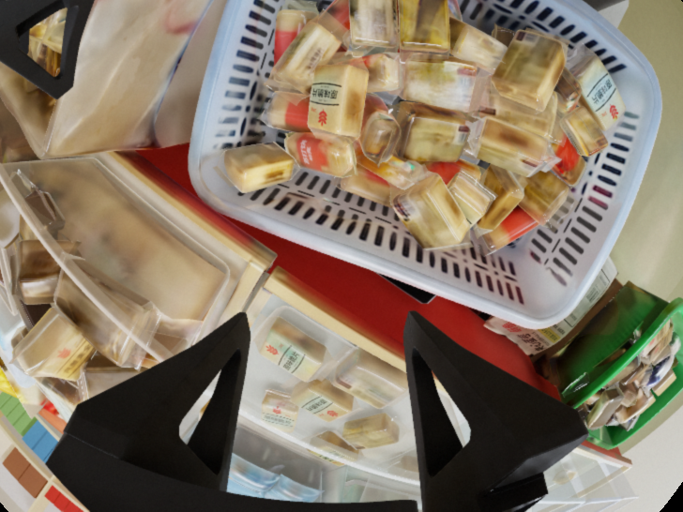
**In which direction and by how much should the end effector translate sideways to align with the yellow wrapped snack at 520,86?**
Right: 0.157 m.

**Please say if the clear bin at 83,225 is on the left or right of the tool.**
Left.

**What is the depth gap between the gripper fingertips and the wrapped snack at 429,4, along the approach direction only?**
~0.169 m.

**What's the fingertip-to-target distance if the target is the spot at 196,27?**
~0.293 m.

